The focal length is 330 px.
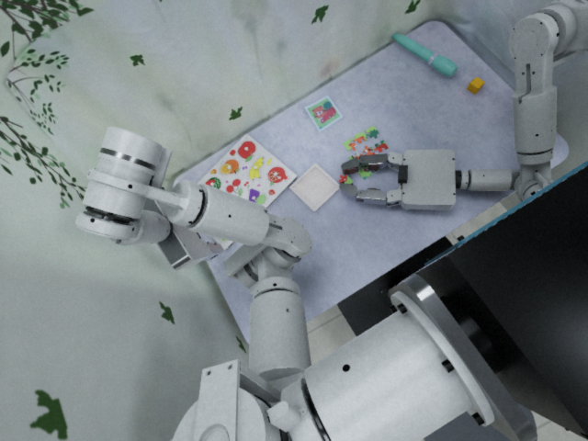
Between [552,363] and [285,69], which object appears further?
[285,69]

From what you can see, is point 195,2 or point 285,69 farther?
point 285,69

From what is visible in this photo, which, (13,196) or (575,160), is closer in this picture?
(13,196)

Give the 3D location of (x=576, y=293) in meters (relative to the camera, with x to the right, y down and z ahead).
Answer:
(0.232, 0.060, 0.272)

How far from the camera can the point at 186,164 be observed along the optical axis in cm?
106.7

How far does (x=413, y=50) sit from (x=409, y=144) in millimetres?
303

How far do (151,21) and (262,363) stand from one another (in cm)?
64.2

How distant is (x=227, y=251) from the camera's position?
3.108ft

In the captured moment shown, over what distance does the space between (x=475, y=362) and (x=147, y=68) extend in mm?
764

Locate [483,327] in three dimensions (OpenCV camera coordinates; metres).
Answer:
(0.180, 0.102, 0.315)

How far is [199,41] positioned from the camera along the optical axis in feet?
2.39

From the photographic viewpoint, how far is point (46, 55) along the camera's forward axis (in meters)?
0.59

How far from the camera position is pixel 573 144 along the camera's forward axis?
90.7cm

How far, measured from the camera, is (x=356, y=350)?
34.9cm

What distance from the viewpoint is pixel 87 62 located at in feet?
2.09

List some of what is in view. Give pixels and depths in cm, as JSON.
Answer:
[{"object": "wooden puzzle board", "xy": [317, 193], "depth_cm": 95.0}, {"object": "picture card", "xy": [319, 111], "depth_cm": 102.1}, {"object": "fruit peg puzzle board", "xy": [269, 160], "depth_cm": 99.5}, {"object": "orange fruit peg", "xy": [234, 164], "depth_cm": 100.9}, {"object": "teal tapered cylinder", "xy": [447, 70], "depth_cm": 95.6}]

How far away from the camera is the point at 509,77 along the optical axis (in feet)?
3.20

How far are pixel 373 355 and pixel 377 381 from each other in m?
0.03
